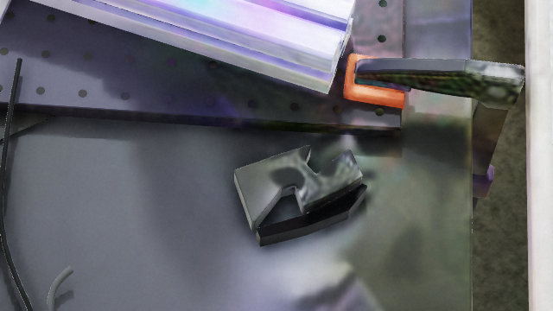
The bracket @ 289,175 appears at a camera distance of 84.4cm.
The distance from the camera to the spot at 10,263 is 81.9cm.
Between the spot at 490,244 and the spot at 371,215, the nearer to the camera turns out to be the spot at 371,215.
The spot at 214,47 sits 86.6cm from the camera.
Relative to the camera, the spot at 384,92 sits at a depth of 86.3cm.
